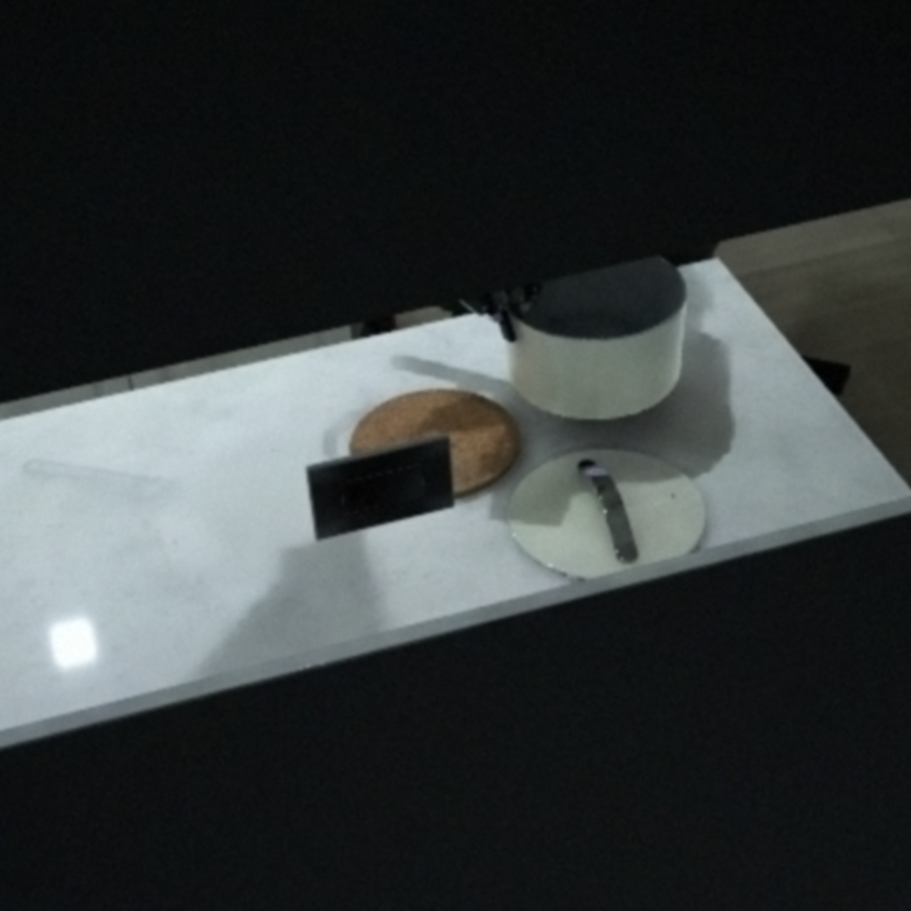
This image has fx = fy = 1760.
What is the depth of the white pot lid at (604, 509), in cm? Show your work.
True span ≈ 20.1 cm
Endpoints: (513, 533), (695, 487)
Span in the image = √((695 - 513)² + (533 - 487)²) = 188 px
Depth = focal length × true span / span in the image = 1760 × 20.1 / 188 = 188.2 cm
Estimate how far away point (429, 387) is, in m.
2.019
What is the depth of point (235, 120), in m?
1.161
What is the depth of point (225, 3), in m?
1.114
